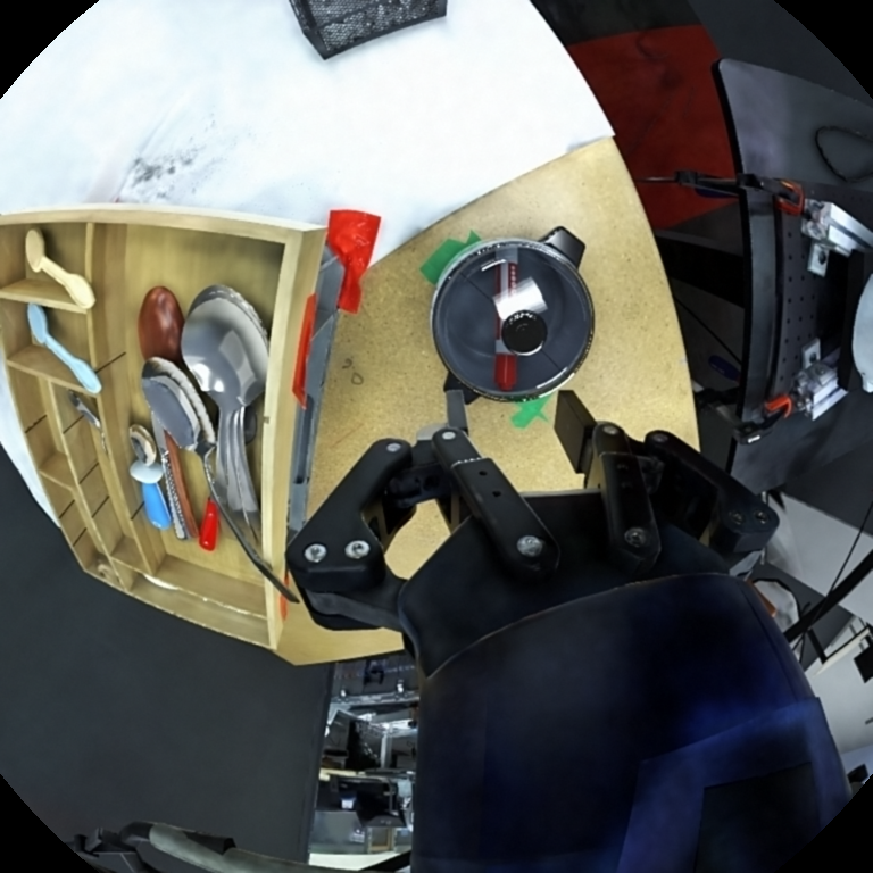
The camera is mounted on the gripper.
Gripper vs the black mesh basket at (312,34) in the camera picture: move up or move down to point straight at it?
up
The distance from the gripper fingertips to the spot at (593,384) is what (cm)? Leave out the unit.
23.3
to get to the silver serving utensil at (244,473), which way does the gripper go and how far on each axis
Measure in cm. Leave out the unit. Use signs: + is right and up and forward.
(-17.2, -7.4, 4.7)
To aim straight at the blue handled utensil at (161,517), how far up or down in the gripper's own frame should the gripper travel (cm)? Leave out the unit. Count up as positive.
-13.6
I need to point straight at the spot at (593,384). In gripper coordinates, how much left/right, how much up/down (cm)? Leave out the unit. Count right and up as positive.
(12.7, -6.3)
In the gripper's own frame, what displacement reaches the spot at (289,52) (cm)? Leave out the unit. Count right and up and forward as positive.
(-16.0, 26.4, 17.2)
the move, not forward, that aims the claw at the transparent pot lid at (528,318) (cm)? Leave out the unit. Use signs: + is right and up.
(2.6, 2.2)
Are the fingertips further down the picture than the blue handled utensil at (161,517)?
no
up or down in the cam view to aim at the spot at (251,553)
down
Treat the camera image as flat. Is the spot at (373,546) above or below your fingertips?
below
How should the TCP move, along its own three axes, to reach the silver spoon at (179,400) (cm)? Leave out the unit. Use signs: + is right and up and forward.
(-21.6, -1.7, 5.2)
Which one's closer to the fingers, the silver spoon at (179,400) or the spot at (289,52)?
silver spoon at (179,400)
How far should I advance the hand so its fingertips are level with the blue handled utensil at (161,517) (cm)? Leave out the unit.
5.3
